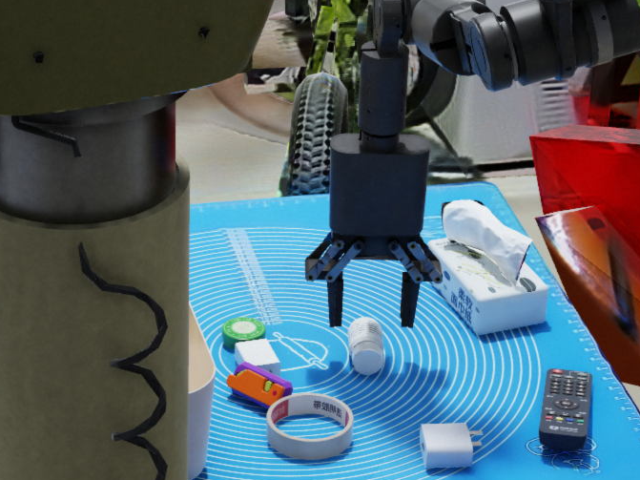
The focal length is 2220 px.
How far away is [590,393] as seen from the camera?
224.3cm

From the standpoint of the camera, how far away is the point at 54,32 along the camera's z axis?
1.363m

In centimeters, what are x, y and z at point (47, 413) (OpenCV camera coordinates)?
(-18.7, 11.9, 153.5)

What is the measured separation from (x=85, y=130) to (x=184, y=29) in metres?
0.098

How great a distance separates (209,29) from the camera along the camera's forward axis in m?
1.407

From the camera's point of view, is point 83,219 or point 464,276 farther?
point 464,276

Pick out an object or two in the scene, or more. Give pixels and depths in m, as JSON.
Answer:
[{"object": "tape roll", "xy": [298, 444], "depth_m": 2.143}, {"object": "black remote control", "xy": [561, 429], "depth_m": 2.159}, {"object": "white charger", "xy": [445, 448], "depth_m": 2.134}]

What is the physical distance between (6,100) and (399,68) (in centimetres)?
80.0

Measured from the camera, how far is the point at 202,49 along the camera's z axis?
141.5 centimetres

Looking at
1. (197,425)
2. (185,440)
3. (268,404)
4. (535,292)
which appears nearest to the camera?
(185,440)

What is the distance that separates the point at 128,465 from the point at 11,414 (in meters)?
0.089

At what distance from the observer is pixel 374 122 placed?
2.154 metres

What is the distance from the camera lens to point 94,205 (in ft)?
4.816

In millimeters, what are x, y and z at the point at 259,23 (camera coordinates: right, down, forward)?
(-39, -140, 1440)

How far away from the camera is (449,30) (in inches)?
76.31

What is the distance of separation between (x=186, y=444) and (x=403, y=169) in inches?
24.39

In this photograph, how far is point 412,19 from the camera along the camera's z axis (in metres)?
2.022

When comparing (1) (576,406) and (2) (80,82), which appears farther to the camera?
(1) (576,406)
